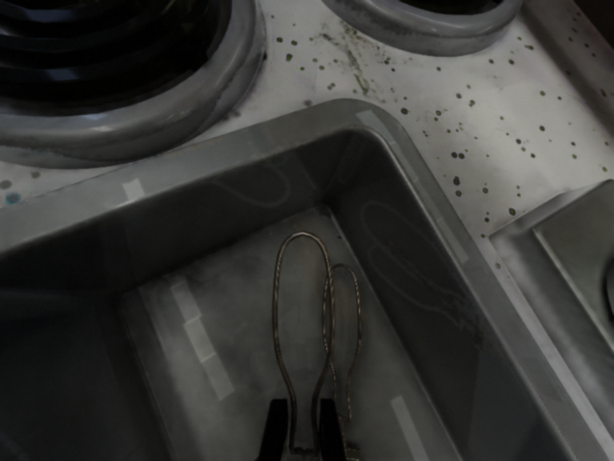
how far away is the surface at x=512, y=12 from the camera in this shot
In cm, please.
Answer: about 11.9 cm
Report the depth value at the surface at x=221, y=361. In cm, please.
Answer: about 13.1 cm
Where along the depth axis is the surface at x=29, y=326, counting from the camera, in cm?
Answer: about 8.7 cm
